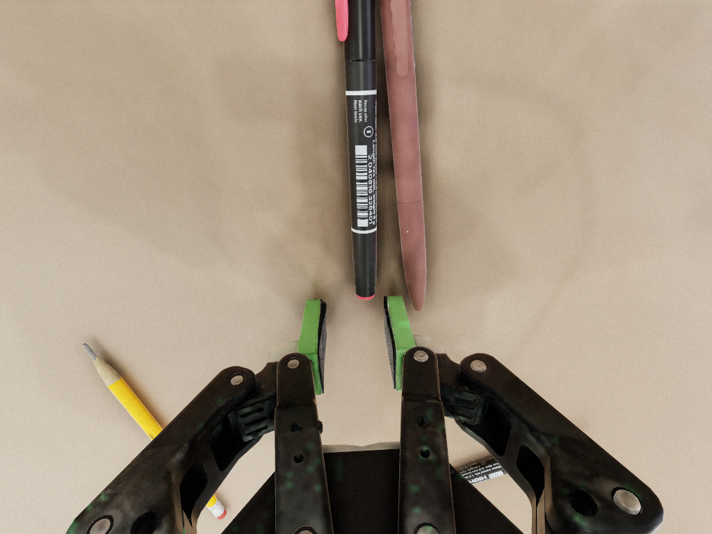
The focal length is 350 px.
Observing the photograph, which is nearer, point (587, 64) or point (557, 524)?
point (557, 524)

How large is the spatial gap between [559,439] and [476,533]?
0.034 metres

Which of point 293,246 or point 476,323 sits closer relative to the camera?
point 293,246

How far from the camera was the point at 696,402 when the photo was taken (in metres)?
0.210

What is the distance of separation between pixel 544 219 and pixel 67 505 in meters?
0.352

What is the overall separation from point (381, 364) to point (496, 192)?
105 millimetres

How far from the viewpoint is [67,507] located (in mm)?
246

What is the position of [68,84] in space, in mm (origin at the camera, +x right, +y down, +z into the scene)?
(-101, -64, 123)

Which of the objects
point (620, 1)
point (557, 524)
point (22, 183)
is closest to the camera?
point (557, 524)

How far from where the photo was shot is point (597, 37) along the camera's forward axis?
0.395 ft

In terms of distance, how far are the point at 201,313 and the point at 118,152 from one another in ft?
0.255

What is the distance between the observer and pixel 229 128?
131 mm

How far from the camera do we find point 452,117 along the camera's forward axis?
0.131m

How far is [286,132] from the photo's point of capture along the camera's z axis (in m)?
0.132

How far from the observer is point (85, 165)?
13.6cm

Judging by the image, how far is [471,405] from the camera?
117 millimetres

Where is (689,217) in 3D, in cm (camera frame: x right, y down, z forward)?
(14.6, -2.2, 15.3)
